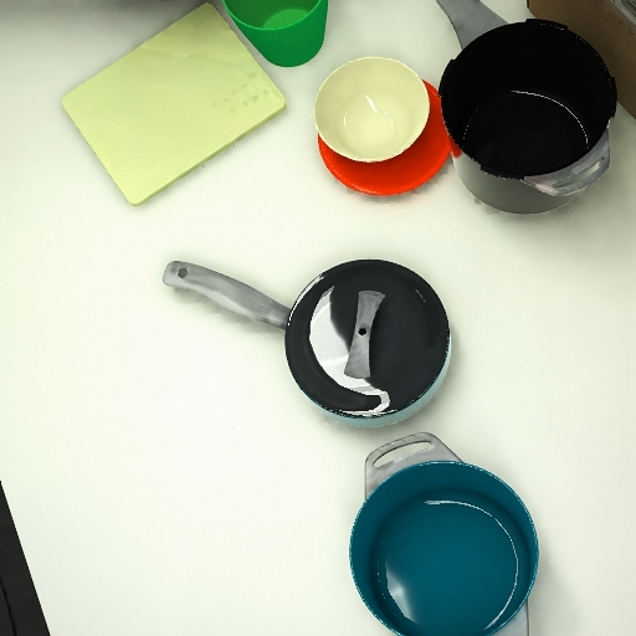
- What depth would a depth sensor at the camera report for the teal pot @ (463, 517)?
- The distance from the camera to the teal pot @ (463, 517) is 36.3 inches.
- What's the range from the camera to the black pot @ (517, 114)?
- The camera is separated from the black pot @ (517, 114) by 39.7 inches.
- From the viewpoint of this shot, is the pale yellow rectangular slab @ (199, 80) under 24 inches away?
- No.
